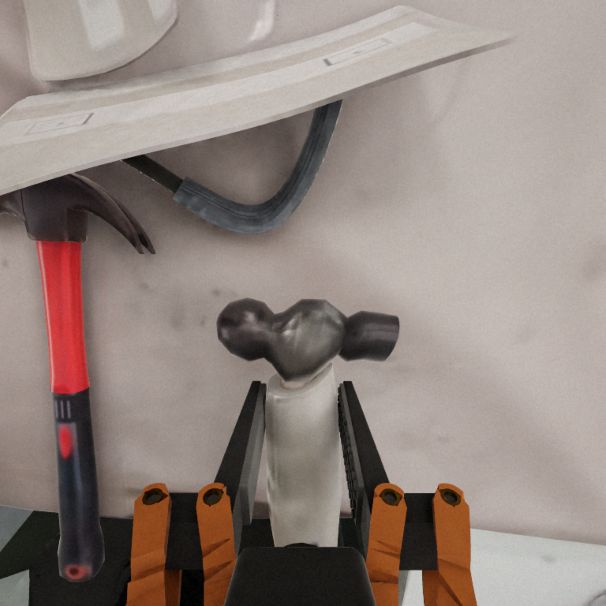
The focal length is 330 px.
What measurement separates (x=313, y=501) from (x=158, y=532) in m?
0.087

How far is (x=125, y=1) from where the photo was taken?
161 millimetres

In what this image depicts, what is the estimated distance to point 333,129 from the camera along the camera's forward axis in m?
0.169

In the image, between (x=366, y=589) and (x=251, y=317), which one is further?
(x=251, y=317)

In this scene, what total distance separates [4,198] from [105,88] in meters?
0.087

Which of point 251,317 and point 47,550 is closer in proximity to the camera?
point 251,317

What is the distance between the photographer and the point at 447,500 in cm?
10.4

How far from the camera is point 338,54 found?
0.164 metres

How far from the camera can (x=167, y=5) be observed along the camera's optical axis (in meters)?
0.148

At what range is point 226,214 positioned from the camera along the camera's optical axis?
0.613 feet

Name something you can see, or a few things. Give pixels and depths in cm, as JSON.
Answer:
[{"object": "curved panel", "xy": [321, 69], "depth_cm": 15.3}, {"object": "ball peen hammer", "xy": [310, 351], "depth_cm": 14.9}]

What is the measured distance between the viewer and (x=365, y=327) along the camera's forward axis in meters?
0.156

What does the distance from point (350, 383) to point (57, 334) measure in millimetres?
182

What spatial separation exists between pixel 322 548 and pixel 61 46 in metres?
0.268

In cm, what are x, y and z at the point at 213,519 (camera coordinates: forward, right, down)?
(9.7, -2.6, 6.4)

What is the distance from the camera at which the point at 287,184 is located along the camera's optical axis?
0.196 meters

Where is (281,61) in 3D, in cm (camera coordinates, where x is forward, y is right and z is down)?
(18.0, -1.2, -13.3)

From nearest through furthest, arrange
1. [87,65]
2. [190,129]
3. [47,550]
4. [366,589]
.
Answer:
[366,589], [190,129], [87,65], [47,550]
